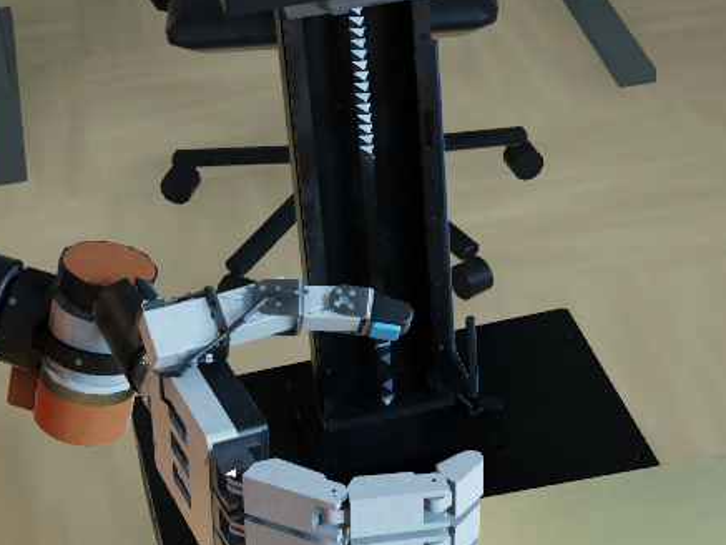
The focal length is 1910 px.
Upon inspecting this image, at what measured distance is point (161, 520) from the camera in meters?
1.969

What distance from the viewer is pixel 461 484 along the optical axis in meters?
1.076

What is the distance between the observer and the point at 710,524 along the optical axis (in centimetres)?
138.5

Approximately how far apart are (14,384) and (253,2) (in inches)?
13.09

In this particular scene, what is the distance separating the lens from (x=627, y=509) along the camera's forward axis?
1405 mm

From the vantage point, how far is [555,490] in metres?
1.427

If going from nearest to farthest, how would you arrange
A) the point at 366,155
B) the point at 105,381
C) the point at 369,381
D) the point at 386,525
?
the point at 386,525, the point at 105,381, the point at 366,155, the point at 369,381

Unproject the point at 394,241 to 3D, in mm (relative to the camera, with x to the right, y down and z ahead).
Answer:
(32, -31, 1938)

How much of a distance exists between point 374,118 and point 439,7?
84.5 centimetres

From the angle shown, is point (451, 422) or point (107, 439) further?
point (451, 422)

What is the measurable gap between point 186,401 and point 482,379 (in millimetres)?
1021

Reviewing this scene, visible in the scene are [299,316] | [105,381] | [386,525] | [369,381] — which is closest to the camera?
[386,525]

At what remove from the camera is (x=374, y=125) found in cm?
185.8

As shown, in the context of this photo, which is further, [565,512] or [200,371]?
[565,512]

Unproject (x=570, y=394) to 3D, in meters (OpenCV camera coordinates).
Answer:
(0.227, 0.134, 2.089)

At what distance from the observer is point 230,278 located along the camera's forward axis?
2.896m

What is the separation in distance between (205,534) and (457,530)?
0.160 m

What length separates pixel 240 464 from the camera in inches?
42.93

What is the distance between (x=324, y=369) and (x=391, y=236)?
0.153 metres

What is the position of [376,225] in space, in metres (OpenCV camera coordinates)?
(0.013, -0.047, 1.883)

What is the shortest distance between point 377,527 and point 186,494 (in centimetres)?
16.5

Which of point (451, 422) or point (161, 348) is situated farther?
point (451, 422)

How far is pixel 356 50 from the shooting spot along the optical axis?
1775 millimetres
